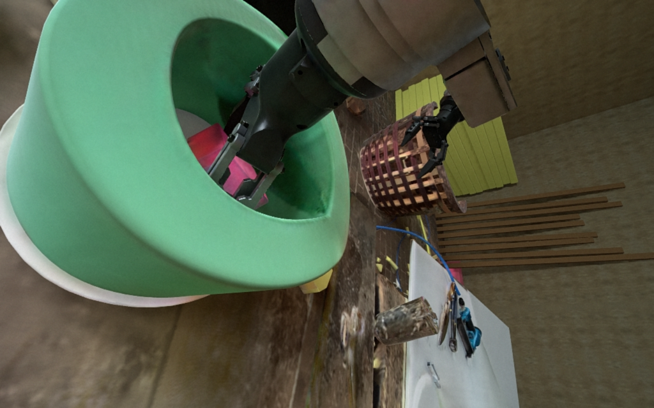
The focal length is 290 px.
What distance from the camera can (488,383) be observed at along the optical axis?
1.359 meters

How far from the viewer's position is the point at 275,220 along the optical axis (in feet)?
0.618

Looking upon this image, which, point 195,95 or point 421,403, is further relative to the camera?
point 421,403

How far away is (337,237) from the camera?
24.2cm

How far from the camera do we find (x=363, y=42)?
129 mm

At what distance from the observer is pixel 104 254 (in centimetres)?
15.2

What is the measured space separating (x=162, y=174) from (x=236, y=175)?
0.108 metres

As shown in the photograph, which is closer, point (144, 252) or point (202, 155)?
point (144, 252)

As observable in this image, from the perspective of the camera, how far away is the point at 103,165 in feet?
0.388

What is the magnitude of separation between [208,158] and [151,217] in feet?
0.365

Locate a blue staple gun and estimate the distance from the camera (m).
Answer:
[470, 335], 1.148 m

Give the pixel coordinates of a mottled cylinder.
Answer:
(408,327)

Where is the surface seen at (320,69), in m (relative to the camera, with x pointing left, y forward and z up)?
(0.003, 0.149, 0.069)

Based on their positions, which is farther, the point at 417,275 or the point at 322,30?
the point at 417,275

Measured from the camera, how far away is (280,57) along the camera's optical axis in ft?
0.548

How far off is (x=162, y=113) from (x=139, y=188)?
4.3 centimetres

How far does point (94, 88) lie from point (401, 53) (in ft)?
0.433

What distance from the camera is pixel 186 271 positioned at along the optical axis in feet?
0.459

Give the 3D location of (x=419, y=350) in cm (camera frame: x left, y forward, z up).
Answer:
(-25.4, 80.2, -40.3)
